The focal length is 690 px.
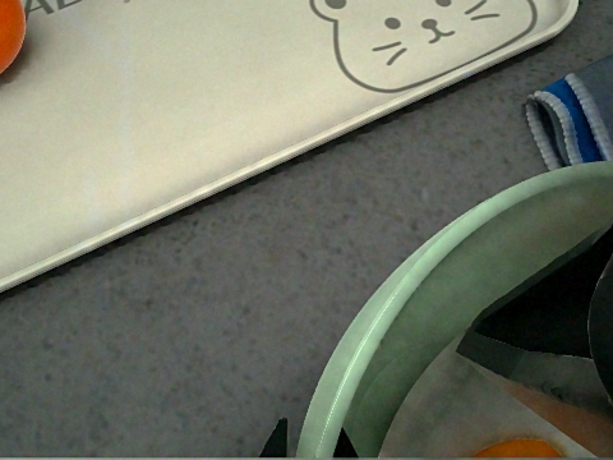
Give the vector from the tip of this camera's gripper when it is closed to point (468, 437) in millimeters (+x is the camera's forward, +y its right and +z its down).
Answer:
(34, 38, 10)

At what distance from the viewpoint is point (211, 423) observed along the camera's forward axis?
27.1 centimetres

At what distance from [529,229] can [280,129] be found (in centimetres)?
21.3

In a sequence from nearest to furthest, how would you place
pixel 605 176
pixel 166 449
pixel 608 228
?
pixel 608 228 < pixel 605 176 < pixel 166 449

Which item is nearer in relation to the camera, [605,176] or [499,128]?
[605,176]

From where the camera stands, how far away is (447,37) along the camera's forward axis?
368 mm

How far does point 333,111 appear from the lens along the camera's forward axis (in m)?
0.35

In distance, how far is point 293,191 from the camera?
32.9 centimetres

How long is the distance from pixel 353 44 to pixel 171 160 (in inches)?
4.61

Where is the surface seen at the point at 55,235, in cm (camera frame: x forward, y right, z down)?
(32.9, -11.9, 0.3)

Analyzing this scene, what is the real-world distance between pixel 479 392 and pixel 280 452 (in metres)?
0.07

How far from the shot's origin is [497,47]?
359mm

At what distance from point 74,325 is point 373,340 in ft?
0.75

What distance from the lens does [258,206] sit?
327 mm

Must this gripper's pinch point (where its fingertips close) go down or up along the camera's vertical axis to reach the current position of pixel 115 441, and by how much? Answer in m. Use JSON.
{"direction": "down", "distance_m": 0.044}

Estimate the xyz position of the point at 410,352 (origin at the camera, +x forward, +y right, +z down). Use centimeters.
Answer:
(18.1, 2.7, 3.2)

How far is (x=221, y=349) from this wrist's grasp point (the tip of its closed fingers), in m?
0.16

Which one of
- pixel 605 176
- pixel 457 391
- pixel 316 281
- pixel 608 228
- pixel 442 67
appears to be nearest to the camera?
pixel 608 228

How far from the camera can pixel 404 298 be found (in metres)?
0.11

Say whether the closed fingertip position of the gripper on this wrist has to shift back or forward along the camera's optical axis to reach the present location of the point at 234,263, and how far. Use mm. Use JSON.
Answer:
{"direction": "forward", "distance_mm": 181}

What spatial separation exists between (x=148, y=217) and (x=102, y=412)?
0.280 ft

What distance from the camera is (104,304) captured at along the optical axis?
0.31 metres

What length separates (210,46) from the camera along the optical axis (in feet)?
1.28

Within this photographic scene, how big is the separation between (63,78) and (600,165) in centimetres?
33.5

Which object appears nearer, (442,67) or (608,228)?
(608,228)

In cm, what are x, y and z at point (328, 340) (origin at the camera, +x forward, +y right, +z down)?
(28.4, 0.9, 4.5)
